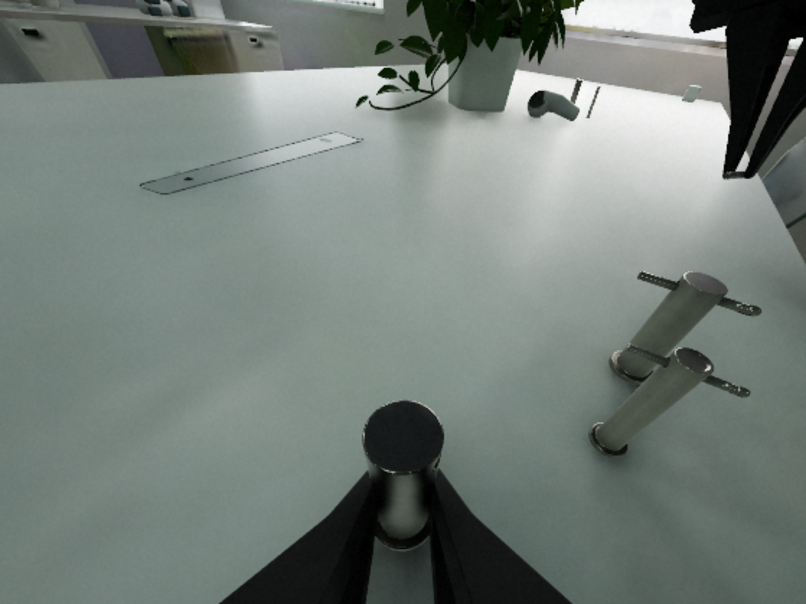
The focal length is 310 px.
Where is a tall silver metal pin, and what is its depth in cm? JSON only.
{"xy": [405, 499], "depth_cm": 7.6}
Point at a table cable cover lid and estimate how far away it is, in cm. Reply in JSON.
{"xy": [245, 165], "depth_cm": 36.3}
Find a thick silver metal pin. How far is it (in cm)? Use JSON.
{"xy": [702, 297], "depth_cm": 13.8}
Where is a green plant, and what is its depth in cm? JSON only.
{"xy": [493, 9], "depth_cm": 54.5}
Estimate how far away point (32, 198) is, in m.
0.271
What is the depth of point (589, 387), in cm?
17.7
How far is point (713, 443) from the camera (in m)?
0.159
